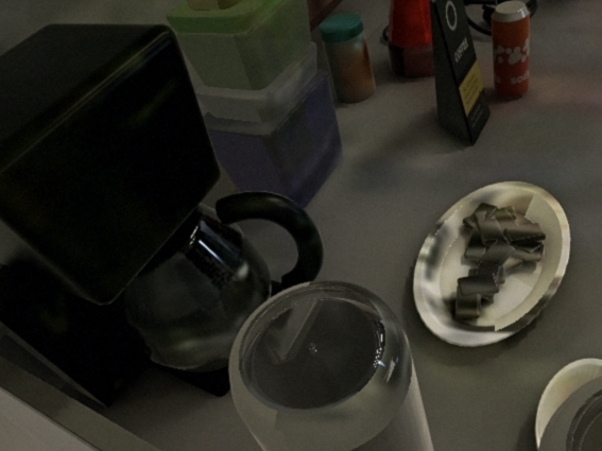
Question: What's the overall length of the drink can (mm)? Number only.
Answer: 125

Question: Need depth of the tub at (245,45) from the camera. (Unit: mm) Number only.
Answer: 566

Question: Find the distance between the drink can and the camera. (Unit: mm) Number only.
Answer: 713

